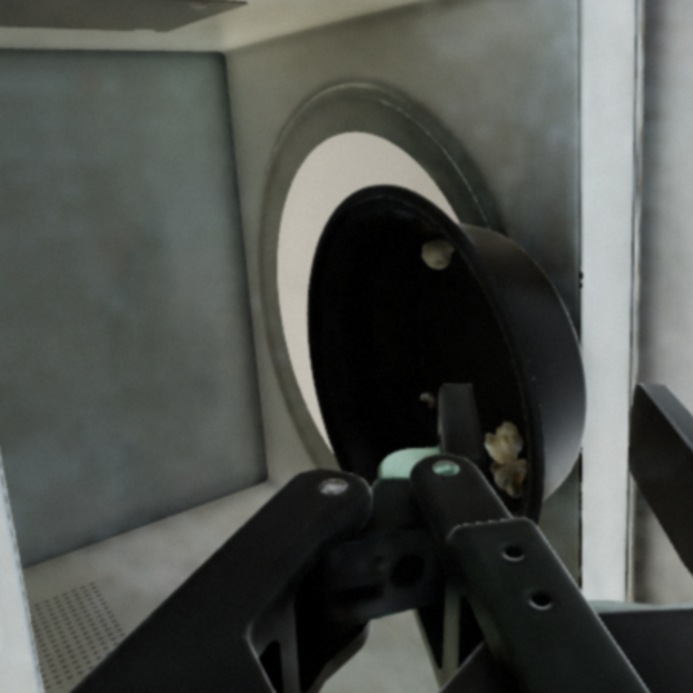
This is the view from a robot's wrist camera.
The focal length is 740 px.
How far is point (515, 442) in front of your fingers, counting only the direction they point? 153 millimetres in the pointing direction.
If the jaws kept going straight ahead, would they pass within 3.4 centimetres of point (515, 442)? No.
